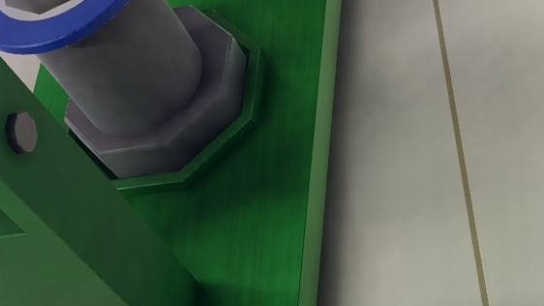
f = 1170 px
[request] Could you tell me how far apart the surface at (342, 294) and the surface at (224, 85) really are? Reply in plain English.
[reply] The surface at (224, 85) lies at a distance from the surface at (342, 294) of about 2 inches.
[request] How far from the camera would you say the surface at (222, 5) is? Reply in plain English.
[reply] From the viewpoint of this photo, the surface at (222, 5) is 12 inches away.
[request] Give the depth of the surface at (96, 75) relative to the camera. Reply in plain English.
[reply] Relative to the camera, the surface at (96, 75) sits at a depth of 10 inches.
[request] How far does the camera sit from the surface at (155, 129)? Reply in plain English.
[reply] The surface at (155, 129) has a depth from the camera of 11 inches.
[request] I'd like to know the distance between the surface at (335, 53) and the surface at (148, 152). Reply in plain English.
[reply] Going straight from the surface at (335, 53) to the surface at (148, 152) covers 2 inches.
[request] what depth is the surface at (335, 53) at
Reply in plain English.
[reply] The camera sees the surface at (335, 53) at a depth of 12 inches.
